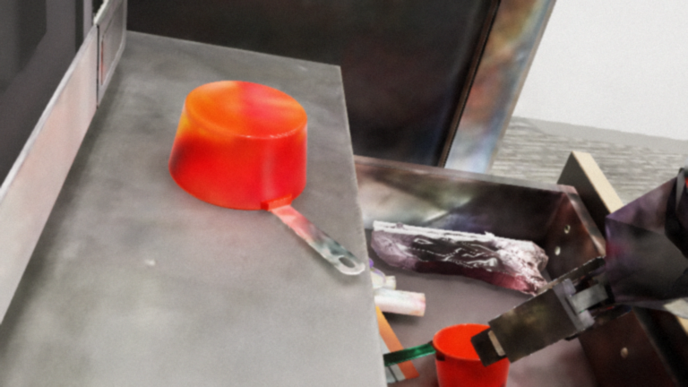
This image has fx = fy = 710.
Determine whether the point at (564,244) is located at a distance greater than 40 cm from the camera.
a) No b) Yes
b
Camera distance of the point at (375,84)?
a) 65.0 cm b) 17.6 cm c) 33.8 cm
a
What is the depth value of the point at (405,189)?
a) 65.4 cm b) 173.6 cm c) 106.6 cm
a
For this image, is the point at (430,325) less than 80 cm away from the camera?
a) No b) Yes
b
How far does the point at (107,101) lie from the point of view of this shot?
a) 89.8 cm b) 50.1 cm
b
